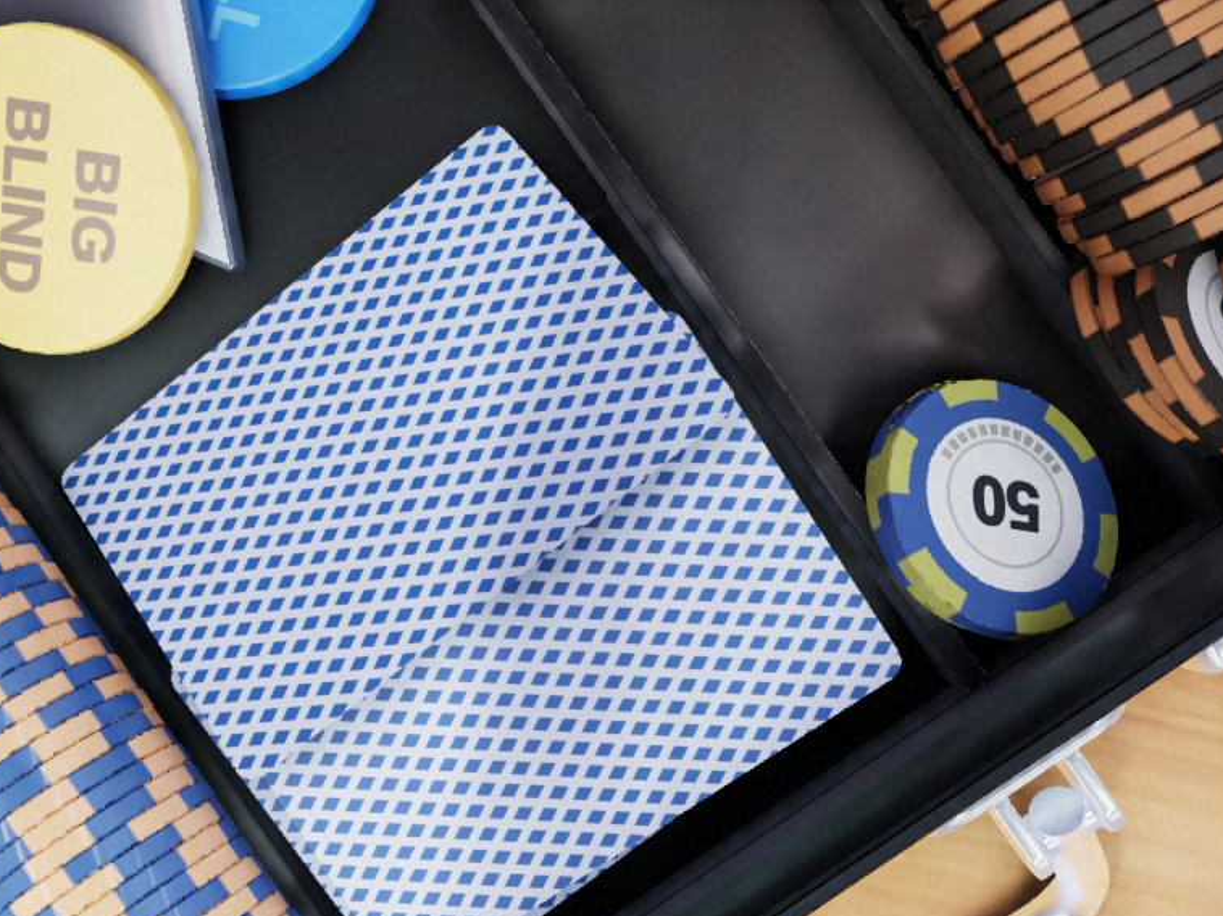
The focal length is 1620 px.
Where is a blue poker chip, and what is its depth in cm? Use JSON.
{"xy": [954, 521], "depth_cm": 23.2}
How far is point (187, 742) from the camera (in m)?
0.245
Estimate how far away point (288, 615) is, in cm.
23.6
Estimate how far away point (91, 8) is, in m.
0.243
